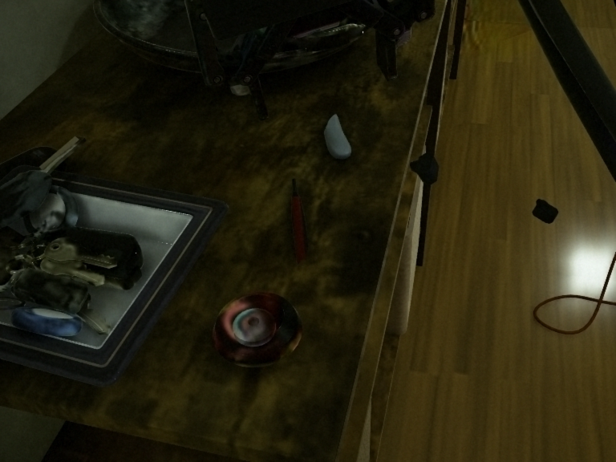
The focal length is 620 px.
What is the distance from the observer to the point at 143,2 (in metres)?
0.65

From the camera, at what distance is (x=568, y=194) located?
1.59 metres

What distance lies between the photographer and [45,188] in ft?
1.30

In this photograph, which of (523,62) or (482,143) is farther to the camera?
(523,62)

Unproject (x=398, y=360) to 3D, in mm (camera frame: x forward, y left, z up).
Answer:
(1236, -180, -258)

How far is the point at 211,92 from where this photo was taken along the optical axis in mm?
550

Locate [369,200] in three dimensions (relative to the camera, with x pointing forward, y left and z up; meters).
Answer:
(0.430, -0.042, 0.021)

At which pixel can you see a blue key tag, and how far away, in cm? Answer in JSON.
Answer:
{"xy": [55, 322], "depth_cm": 32.3}

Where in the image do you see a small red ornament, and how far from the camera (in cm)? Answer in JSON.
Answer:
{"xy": [263, 329], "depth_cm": 31.3}

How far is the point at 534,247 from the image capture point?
1451 mm

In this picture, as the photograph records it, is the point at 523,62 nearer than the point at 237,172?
No

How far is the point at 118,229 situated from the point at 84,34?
32.1cm

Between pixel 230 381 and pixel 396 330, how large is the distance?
0.83m

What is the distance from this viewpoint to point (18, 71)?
1.808 feet

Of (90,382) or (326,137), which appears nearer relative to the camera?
(90,382)

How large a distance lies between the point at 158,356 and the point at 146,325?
26 mm

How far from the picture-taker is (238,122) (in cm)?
51.2

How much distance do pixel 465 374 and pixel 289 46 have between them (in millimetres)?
870

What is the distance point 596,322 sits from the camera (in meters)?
1.28
